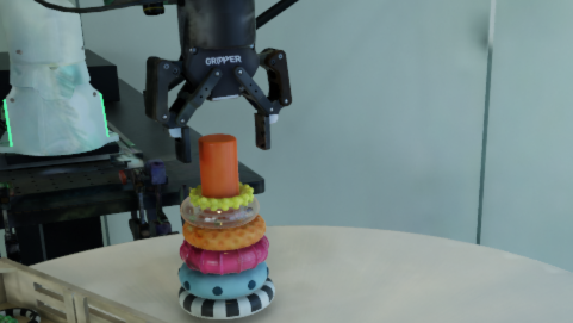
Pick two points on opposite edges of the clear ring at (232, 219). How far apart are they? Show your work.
Actual span ≈ 8.1 cm
Edges: (179, 212), (258, 212)
Apparent span = 258 − 179 = 79 px
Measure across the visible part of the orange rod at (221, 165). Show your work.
Actual span ≈ 3.8 cm
Edges: (200, 167), (238, 165)
Apparent span = √((238 − 200)² + (167 − 165)²) = 38 px
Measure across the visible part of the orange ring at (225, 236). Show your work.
Actual span ≈ 8.4 cm
Edges: (184, 238), (265, 229)
Apparent span = √((265 − 184)² + (238 − 229)²) = 81 px
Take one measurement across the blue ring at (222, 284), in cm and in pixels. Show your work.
Actual span ≈ 9.1 cm
Edges: (179, 281), (265, 279)
Apparent span = √((265 − 179)² + (281 − 279)²) = 86 px
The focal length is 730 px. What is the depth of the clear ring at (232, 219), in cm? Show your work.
Distance from the camera = focal length × actual span ÷ apparent span = 730 × 8.1 ÷ 79 = 74.8 cm
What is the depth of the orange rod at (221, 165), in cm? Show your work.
Distance from the camera = focal length × actual span ÷ apparent span = 730 × 3.8 ÷ 38 = 73.0 cm
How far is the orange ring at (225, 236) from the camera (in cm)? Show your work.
Distance from the camera = focal length × actual span ÷ apparent span = 730 × 8.4 ÷ 81 = 75.7 cm
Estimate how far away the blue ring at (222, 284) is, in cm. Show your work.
Distance from the camera = focal length × actual span ÷ apparent span = 730 × 9.1 ÷ 86 = 77.2 cm
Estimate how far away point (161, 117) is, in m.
0.694
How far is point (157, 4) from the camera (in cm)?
74.0
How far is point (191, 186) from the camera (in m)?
1.165
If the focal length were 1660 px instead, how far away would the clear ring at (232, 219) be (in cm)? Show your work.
Distance from the camera = focal length × actual span ÷ apparent span = 1660 × 8.1 ÷ 79 = 170.2 cm
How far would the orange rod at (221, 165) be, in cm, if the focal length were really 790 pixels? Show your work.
Distance from the camera = focal length × actual span ÷ apparent span = 790 × 3.8 ÷ 38 = 79.0 cm
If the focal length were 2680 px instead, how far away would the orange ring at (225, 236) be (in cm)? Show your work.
Distance from the camera = focal length × actual span ÷ apparent span = 2680 × 8.4 ÷ 81 = 277.9 cm
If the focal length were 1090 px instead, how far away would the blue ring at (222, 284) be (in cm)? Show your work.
Distance from the camera = focal length × actual span ÷ apparent span = 1090 × 9.1 ÷ 86 = 115.3 cm
